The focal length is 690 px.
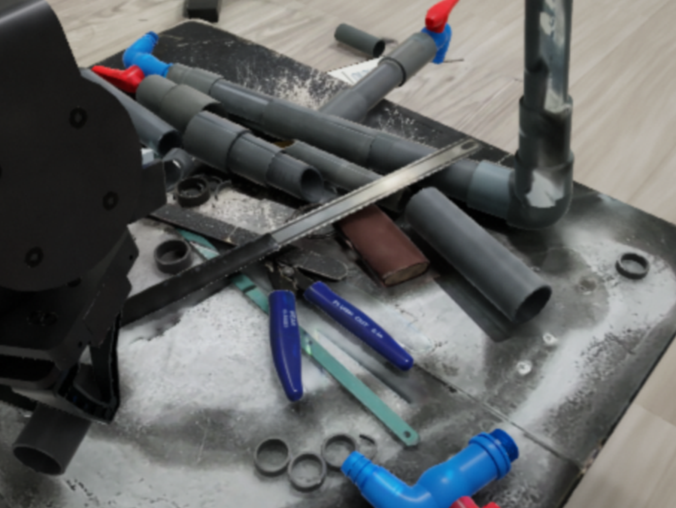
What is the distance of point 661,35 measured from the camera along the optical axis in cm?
128.0

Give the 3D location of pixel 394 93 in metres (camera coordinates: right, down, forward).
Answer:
(0.094, -0.267, 1.151)

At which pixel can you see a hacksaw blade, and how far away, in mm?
[275,236], 503 mm

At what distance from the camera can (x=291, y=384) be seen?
1.366 ft

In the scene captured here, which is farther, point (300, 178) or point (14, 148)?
point (300, 178)

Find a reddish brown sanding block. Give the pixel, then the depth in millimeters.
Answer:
(393, 250), 495 millimeters

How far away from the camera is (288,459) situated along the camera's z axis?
0.392m

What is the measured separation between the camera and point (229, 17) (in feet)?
4.433

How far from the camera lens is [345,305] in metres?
0.469

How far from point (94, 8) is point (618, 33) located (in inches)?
40.20

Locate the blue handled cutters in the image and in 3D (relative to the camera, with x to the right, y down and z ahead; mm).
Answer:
(285, 296), at (-36, 29, 472)

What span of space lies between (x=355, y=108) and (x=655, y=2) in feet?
3.448

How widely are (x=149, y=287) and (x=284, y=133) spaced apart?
0.191 metres

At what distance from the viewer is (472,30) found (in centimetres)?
130.1

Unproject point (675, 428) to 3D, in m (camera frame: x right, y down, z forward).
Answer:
(0.341, 0.176, 0.708)

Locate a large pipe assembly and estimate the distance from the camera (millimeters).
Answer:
[548,69], 431 millimeters

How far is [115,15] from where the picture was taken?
1362 mm

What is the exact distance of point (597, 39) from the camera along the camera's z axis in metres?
1.271

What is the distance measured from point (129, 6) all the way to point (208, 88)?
887 mm

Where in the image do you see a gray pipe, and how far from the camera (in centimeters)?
[499,269], 46.1 centimeters

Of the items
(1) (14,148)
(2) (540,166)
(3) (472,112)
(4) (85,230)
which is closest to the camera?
(1) (14,148)

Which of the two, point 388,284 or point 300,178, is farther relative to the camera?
point 300,178
